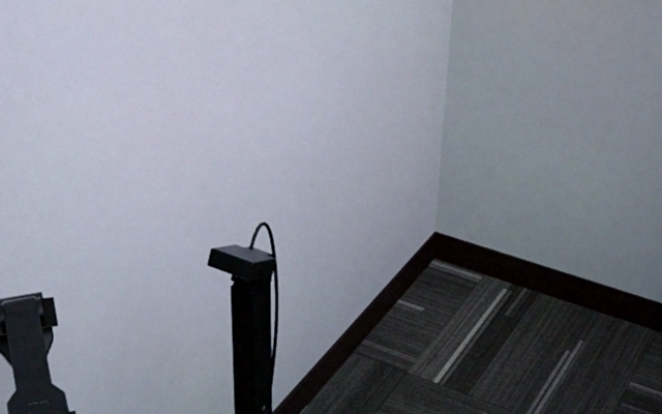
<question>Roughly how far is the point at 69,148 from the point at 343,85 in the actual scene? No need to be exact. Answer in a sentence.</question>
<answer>The real-world distance between the point at 69,148 and the point at 343,85 is approximately 0.9 metres.</answer>
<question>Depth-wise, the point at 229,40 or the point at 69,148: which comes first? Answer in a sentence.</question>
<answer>Of the point at 229,40 and the point at 69,148, the camera is closer to the point at 69,148.</answer>
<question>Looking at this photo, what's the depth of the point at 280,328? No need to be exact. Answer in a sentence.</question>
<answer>The distance from the camera to the point at 280,328 is 2.7 metres.</answer>
